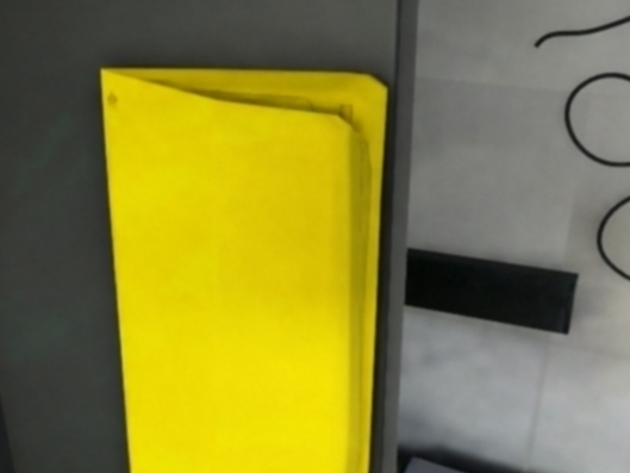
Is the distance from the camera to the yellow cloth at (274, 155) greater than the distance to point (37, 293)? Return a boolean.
false
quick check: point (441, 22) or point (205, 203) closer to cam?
point (205, 203)
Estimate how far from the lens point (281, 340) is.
around 235mm
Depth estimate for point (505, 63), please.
around 908mm
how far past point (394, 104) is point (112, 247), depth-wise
around 54mm
